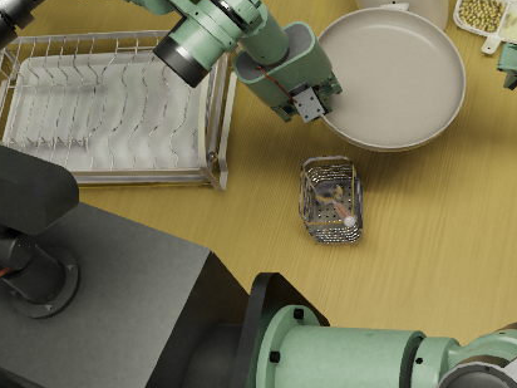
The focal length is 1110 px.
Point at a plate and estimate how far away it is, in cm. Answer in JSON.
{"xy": [397, 84], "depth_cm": 147.4}
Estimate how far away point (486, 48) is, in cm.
171.7
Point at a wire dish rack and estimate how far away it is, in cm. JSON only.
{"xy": [205, 146], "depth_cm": 163.6}
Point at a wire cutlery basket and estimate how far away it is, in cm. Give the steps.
Position in the image: (333, 226)
Endpoints: (331, 156), (331, 246)
Size in pixels = 246 − 156 = 90 px
Real size ≈ 13.3 cm
Distance = focal length × real size / size in pixels = 1110 × 13.3 / 90 = 164.0 cm
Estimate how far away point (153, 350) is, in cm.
95.4
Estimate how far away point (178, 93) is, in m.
1.815
